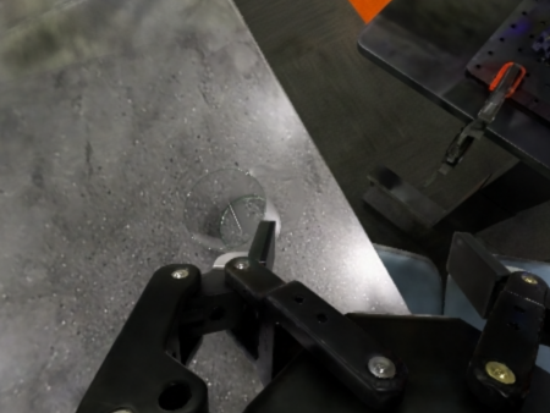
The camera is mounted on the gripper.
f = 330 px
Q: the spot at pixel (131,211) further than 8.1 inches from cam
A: yes
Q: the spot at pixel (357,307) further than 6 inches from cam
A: yes
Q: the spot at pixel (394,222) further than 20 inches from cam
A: yes
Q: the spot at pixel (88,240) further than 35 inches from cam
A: no
